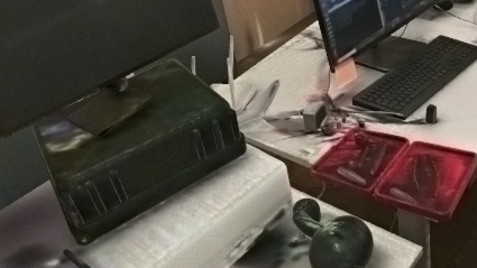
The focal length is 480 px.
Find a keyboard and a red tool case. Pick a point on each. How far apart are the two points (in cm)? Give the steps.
Keyboard: at (436, 70), depth: about 138.5 cm
Red tool case: at (405, 179), depth: about 104.0 cm
Difference across the image: about 31.0 cm
Depth difference = 138.5 - 104.0 = 34.5 cm
Distance = sqrt(difference across the image^2 + depth difference^2) = sqrt(31.0^2 + 34.5^2) = 46.4 cm
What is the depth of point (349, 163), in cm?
112.1
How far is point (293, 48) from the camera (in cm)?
170.8
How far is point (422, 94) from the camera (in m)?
1.301
